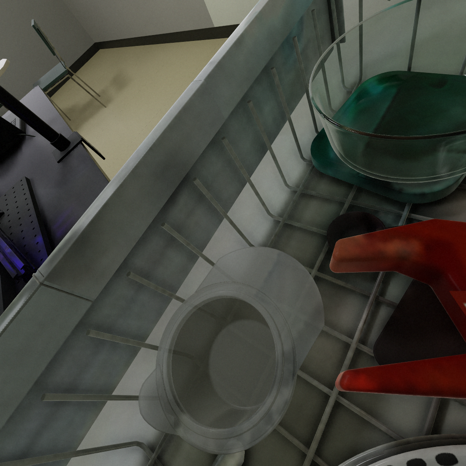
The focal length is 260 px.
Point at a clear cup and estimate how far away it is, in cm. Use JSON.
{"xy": [233, 313], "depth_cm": 19.6}
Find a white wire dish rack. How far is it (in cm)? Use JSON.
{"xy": [128, 257], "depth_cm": 16.3}
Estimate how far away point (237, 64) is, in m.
0.168
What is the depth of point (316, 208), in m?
0.236
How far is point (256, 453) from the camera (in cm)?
16.7
